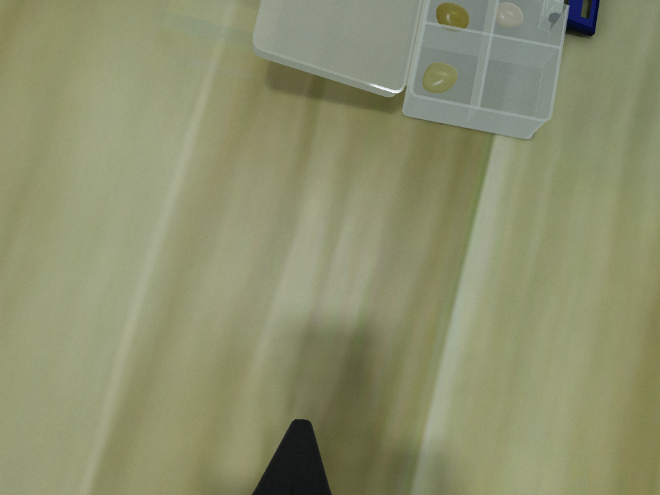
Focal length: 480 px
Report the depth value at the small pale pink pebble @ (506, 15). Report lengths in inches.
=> 8.9 inches
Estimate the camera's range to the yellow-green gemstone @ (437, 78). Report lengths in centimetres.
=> 22.1 centimetres
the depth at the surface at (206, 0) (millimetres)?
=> 236 millimetres
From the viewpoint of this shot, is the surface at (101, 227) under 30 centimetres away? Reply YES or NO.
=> YES
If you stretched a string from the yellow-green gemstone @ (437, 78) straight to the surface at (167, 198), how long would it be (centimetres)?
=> 13.7 centimetres
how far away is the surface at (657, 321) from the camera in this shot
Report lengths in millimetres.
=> 216 millimetres
